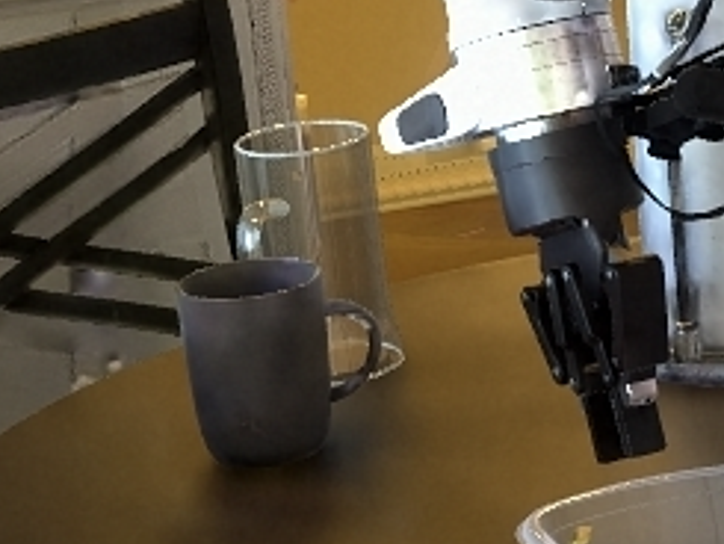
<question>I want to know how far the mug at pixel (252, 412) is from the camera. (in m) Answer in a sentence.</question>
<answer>Seen from the camera, the mug at pixel (252, 412) lies at a depth of 2.37 m.</answer>
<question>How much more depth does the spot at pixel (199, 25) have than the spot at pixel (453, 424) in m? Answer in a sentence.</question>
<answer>The additional distance from the camera to the spot at pixel (199, 25), beyond the spot at pixel (453, 424), is 0.80 m.</answer>
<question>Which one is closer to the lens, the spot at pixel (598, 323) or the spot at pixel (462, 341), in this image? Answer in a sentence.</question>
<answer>Of the spot at pixel (598, 323) and the spot at pixel (462, 341), the one in front from the camera's view is the spot at pixel (598, 323).</answer>
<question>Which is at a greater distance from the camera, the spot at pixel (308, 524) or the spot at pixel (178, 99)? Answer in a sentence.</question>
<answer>Of the spot at pixel (308, 524) and the spot at pixel (178, 99), the one with the larger depth is the spot at pixel (178, 99).</answer>
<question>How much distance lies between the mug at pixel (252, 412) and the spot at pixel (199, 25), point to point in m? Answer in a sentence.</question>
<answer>The estimated distance from the spot at pixel (199, 25) to the mug at pixel (252, 412) is 0.91 m.</answer>
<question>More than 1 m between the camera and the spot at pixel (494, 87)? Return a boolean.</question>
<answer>true</answer>
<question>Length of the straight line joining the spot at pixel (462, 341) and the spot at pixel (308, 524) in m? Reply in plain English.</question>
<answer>Straight-line distance, the spot at pixel (462, 341) to the spot at pixel (308, 524): 0.36 m.</answer>
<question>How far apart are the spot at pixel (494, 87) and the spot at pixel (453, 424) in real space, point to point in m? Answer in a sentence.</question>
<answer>The vector from the spot at pixel (494, 87) to the spot at pixel (453, 424) has a length of 0.41 m.</answer>
